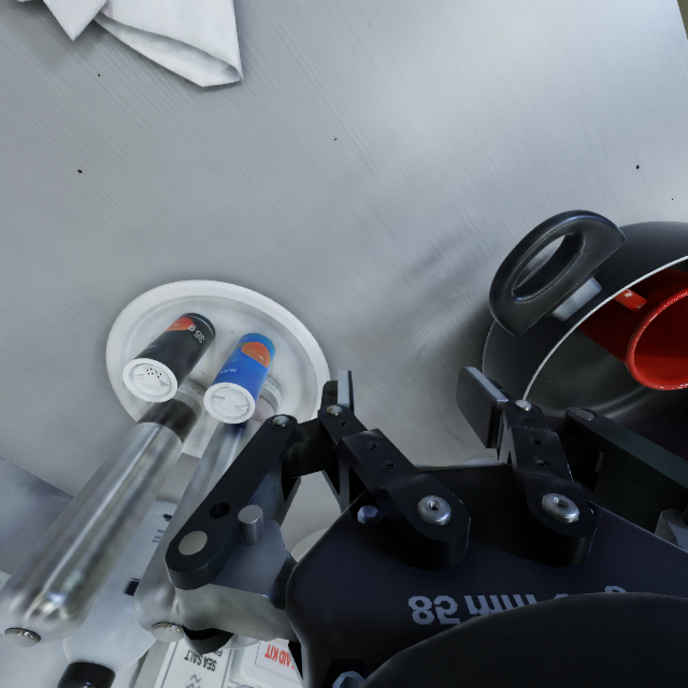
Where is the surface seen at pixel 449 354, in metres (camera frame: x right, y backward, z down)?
(0.111, -0.350, 0.011)

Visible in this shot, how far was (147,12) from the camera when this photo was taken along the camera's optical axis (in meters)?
0.213

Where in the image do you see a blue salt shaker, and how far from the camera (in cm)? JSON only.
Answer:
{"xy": [246, 372], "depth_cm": 27.8}

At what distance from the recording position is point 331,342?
34.5cm

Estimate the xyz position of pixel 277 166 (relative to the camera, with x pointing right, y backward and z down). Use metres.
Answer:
(-0.053, -0.269, -0.143)

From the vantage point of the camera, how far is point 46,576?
0.624 ft

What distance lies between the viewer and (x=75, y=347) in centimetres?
35.0

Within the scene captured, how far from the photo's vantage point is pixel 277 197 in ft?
0.918

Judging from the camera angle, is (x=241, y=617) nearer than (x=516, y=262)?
Yes

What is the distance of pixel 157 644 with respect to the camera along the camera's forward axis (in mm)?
424

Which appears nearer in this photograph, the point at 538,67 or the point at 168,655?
the point at 538,67

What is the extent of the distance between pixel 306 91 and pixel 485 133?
0.139m

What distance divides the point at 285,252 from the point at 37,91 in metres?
0.210

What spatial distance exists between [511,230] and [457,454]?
10.61 inches

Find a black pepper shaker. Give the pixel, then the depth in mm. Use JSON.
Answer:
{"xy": [192, 339], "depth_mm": 295}

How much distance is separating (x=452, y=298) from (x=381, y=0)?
0.734 feet

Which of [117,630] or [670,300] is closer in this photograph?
[670,300]

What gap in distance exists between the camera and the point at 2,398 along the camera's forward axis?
0.382 m

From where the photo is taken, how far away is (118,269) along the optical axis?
12.20 inches
